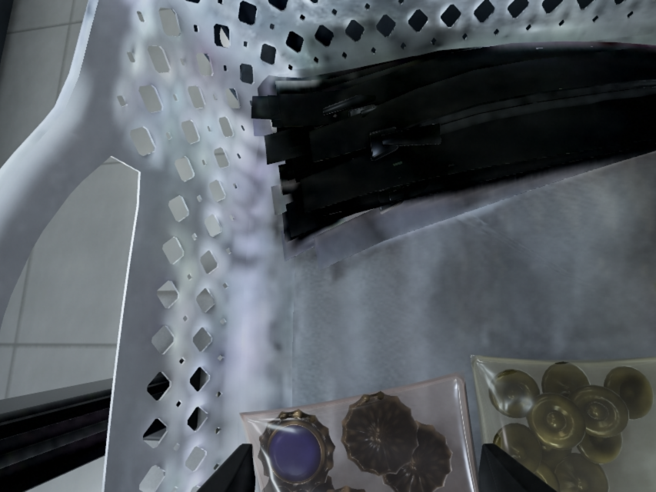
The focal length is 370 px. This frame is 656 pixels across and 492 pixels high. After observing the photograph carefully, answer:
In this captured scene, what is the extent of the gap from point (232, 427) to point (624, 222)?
157 mm

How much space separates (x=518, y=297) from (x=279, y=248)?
91 mm

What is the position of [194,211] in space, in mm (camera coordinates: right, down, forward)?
(-45, -12, 124)

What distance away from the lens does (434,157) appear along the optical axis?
0.122 metres

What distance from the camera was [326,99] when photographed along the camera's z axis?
12.8cm

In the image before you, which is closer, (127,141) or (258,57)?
(127,141)

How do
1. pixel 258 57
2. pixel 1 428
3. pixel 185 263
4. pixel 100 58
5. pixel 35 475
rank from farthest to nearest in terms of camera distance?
pixel 35 475 → pixel 1 428 → pixel 258 57 → pixel 185 263 → pixel 100 58

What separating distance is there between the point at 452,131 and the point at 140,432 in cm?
12.7

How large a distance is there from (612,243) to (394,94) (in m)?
0.092

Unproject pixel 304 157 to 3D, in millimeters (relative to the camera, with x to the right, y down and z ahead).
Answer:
(-8, -31, 131)

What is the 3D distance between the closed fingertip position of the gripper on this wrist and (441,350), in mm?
47

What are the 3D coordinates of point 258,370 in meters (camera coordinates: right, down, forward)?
(-0.026, 0.047, 0.139)

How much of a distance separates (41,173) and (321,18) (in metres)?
0.106

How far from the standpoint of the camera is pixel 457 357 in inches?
5.00

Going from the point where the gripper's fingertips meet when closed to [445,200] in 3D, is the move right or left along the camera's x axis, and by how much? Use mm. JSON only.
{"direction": "right", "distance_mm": 33}

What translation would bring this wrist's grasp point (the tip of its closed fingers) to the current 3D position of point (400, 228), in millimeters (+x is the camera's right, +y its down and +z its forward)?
(17, -64, 39)

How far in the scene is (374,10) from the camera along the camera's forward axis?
0.133 metres

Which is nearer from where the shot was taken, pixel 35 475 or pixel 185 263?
pixel 185 263

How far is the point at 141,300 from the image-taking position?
103mm

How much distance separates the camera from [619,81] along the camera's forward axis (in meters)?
0.113

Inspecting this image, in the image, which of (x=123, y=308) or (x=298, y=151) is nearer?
(x=123, y=308)

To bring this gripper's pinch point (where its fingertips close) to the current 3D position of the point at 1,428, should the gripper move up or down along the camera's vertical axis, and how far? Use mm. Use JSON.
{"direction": "down", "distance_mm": 151}

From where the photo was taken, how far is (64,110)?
85 mm

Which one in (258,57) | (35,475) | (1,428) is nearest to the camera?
(258,57)

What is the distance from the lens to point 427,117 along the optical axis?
0.117 m

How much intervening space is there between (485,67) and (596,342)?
0.322ft

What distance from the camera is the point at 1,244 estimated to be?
7.3 cm
